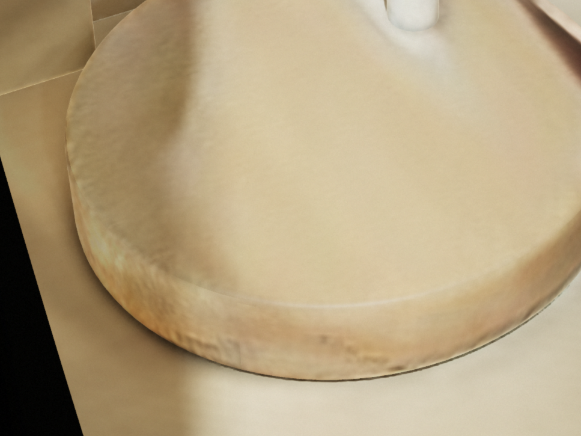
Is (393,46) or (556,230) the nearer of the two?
(556,230)

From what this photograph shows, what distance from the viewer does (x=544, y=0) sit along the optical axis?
1.565ft

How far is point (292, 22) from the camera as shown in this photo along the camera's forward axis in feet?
1.541

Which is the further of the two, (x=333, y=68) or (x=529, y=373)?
(x=333, y=68)

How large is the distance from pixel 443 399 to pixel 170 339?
0.207 ft

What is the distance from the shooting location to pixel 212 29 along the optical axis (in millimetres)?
469

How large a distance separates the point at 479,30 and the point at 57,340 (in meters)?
0.131

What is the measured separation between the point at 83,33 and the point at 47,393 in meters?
0.474

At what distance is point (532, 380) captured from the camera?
0.417 meters

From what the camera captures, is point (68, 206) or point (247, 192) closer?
point (247, 192)

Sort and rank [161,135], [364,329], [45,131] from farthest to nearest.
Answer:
1. [45,131]
2. [161,135]
3. [364,329]

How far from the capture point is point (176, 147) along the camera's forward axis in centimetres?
43.7

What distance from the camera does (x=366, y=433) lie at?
16.00 inches

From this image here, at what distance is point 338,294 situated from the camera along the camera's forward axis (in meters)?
0.400

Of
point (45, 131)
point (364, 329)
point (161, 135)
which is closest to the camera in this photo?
point (364, 329)

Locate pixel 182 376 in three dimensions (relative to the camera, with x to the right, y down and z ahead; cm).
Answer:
(-2.4, 3.6, 42.0)

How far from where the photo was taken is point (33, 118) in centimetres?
48.6

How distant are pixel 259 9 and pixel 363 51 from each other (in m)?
0.031

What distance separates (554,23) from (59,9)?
0.126 meters

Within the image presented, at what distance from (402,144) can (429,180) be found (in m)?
0.014

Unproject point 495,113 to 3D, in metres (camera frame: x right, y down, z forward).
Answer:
(0.049, -0.025, 0.443)

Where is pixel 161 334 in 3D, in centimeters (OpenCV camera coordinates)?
(-2.9, 2.7, 42.5)

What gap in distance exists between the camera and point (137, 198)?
16.73 inches
